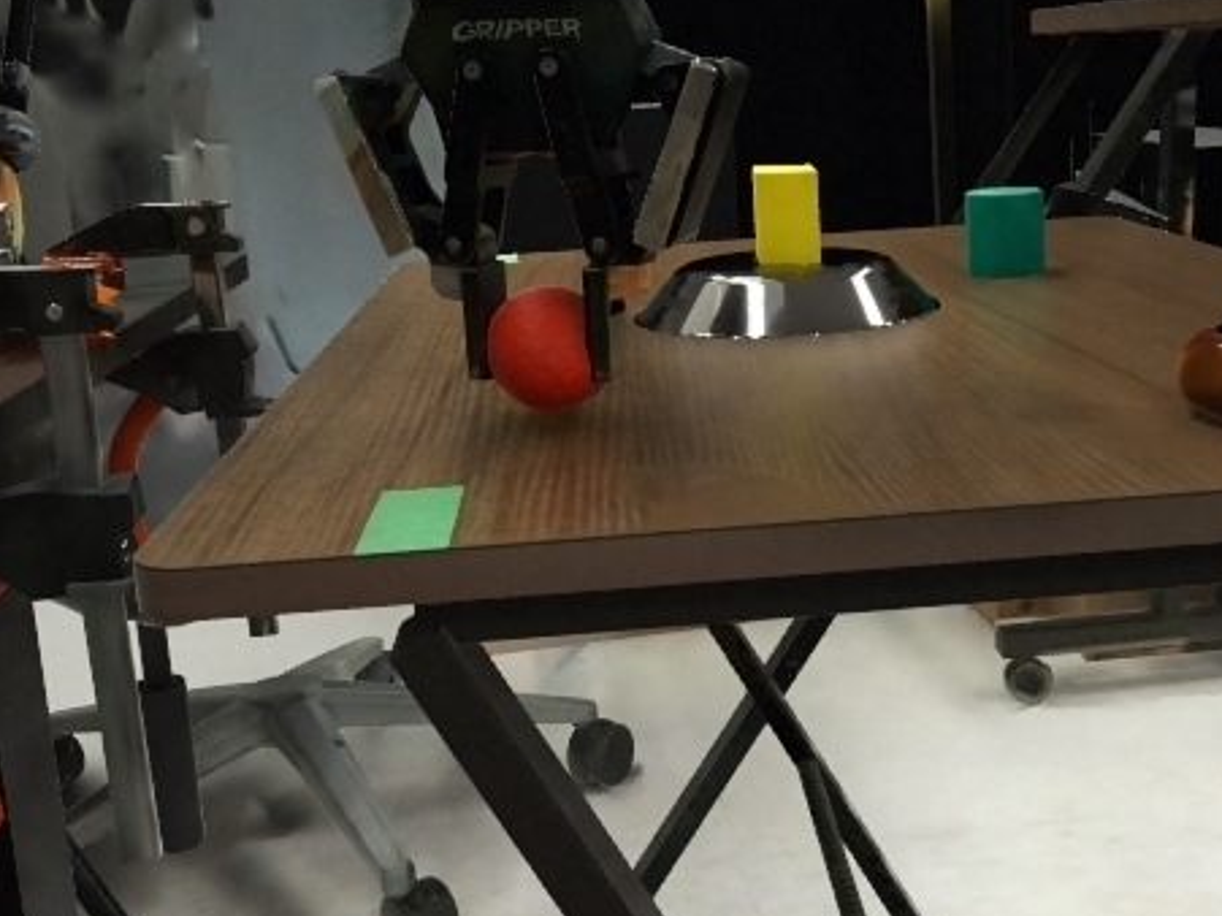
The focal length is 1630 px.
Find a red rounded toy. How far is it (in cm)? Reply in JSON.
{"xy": [527, 331], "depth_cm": 51.8}
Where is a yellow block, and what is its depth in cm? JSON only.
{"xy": [773, 199], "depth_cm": 70.5}
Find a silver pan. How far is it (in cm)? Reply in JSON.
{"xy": [678, 310], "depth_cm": 69.7}
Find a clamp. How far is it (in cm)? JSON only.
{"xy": [20, 543], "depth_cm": 65.3}
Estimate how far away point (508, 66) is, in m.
0.511
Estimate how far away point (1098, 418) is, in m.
0.498
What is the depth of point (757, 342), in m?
0.662
